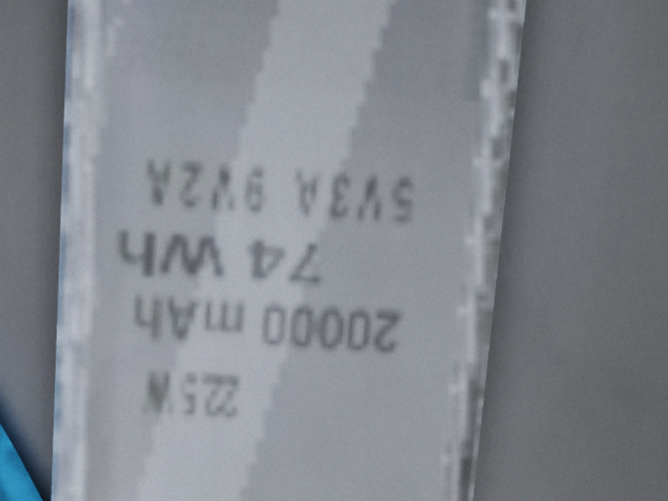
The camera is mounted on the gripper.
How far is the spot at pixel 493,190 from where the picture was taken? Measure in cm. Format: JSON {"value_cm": 11.0}
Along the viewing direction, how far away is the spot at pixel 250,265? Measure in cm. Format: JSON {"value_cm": 10.7}
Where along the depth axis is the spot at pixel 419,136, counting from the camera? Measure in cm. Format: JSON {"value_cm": 10.6}
